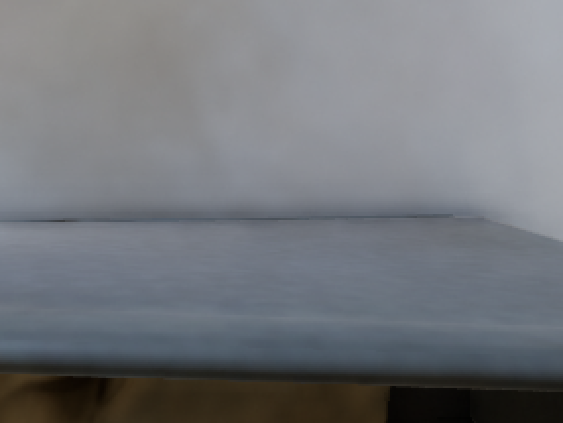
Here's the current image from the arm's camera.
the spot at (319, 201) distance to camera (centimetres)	19.3
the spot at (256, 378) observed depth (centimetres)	6.3
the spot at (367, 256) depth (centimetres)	12.1
